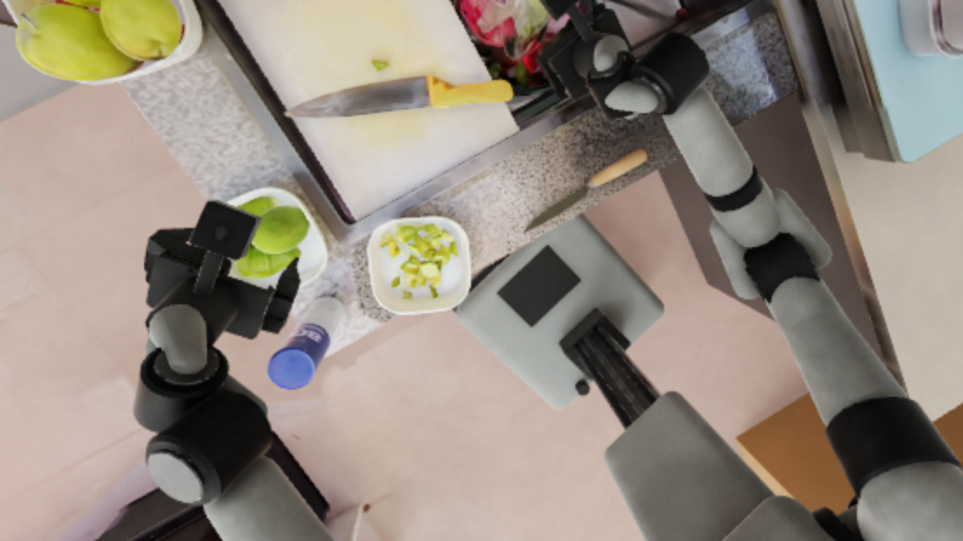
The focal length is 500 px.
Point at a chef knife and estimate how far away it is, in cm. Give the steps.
Position in the image: (369, 101)
Opposite edges: (297, 104), (509, 84)
Span in pixels = √((509 - 297)² + (104 - 84)²) = 213 px
Real span ≈ 28.6 cm
Distance = focal length · real span / span in pixels = 500 · 28.6 / 213 = 67.1 cm
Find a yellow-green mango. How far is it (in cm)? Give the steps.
Position in the image: (44, 39)
Opposite edges: (75, 79), (85, 8)
Span in pixels = √((85 - 75)² + (79 - 8)²) = 72 px
Real span ≈ 7.3 cm
Distance = focal length · real span / span in pixels = 500 · 7.3 / 72 = 50.7 cm
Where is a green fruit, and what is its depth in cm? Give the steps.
Position in the image: (278, 221)
Opposite edges: (274, 253), (290, 205)
Span in pixels = √((290 - 274)² + (253 - 205)²) = 51 px
Real span ≈ 6.4 cm
Distance = focal length · real span / span in pixels = 500 · 6.4 / 51 = 62.7 cm
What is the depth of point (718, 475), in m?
0.642
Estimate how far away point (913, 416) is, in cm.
44.2
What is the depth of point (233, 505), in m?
0.366
